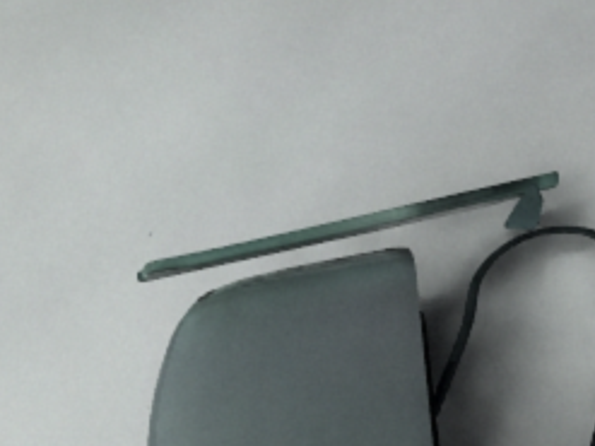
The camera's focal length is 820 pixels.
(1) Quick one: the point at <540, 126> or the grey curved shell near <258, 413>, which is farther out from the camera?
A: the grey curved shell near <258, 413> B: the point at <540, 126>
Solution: B
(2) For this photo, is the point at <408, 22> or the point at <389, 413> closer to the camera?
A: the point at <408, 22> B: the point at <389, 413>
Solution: B
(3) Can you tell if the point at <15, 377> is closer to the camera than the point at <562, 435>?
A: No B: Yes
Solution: A
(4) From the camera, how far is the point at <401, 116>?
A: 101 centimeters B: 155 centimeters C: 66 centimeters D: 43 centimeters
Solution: D
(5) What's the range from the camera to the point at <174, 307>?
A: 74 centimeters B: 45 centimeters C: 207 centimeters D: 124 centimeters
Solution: B
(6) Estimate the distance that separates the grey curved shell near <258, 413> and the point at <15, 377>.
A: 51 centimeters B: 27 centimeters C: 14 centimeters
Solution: B
